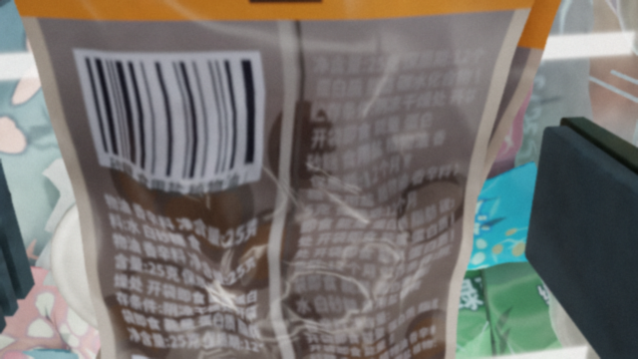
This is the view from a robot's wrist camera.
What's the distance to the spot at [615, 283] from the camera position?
6.6 cm
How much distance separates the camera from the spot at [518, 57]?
9.2 cm
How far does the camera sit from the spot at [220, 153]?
8.0 cm
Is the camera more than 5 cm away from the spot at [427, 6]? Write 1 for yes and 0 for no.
1
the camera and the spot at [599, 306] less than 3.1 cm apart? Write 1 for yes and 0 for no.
0
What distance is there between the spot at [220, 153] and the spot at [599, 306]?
5.4 cm
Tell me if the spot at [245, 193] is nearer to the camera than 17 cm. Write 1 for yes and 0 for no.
1
